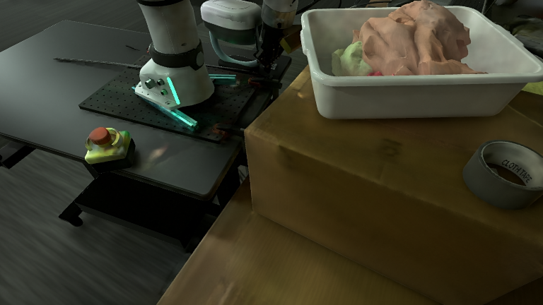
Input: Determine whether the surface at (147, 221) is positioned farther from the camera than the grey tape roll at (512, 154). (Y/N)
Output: Y.
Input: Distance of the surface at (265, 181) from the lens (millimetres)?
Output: 561
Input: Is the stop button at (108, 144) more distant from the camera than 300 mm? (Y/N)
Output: Y.
